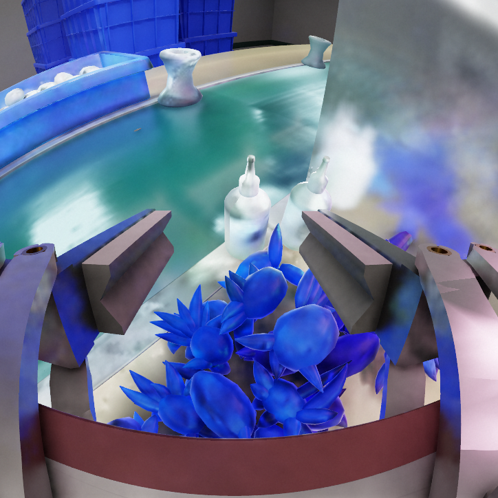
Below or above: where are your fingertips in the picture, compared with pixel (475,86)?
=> below
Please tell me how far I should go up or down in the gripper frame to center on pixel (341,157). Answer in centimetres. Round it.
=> 4 cm up
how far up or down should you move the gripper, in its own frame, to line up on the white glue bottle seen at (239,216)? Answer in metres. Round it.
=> 0.01 m down
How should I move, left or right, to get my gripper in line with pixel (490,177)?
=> right
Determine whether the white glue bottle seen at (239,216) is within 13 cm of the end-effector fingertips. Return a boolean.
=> true
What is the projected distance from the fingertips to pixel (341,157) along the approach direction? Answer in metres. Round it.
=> 0.12 m
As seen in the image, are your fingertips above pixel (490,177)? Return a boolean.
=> false
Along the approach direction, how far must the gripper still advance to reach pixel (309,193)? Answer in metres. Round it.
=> 0.09 m
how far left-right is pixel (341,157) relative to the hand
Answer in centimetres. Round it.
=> 10 cm right
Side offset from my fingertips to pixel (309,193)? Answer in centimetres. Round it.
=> 6 cm right
